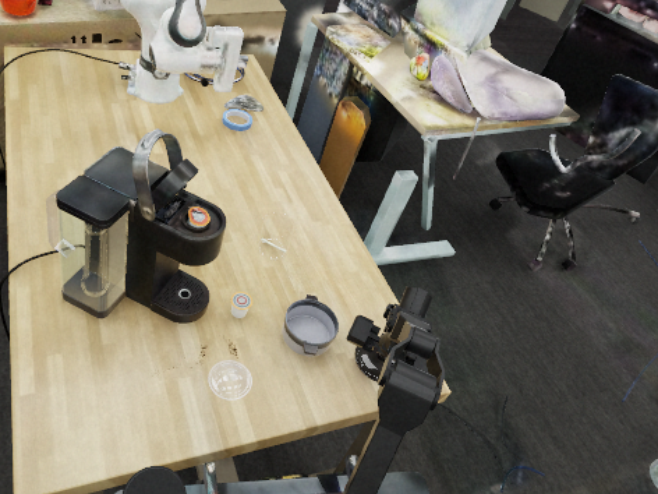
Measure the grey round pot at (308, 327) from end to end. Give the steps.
True size ≈ 13.0 cm
Edges: (288, 307), (328, 347)
Size in the image = √((328 − 288)² + (347 − 307)²) = 57 px
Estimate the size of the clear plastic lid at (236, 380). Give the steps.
True size ≈ 9.2 cm
Edges: (208, 380), (252, 380)
Size in the image = 252 − 208 = 44 px
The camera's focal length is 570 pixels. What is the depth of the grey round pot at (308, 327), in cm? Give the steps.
Distance = focal length × true size ÷ size in the image = 570 × 13.0 ÷ 57 = 130.0 cm
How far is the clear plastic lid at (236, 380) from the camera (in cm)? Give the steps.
Distance = focal length × true size ÷ size in the image = 570 × 9.2 ÷ 44 = 119.2 cm
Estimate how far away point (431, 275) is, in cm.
259.2
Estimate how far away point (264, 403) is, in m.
1.168
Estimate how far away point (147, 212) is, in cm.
109.0
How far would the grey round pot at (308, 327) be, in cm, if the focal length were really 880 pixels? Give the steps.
Distance = focal length × true size ÷ size in the image = 880 × 13.0 ÷ 57 = 200.7 cm
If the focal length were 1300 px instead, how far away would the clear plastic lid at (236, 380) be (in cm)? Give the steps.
Distance = focal length × true size ÷ size in the image = 1300 × 9.2 ÷ 44 = 271.8 cm
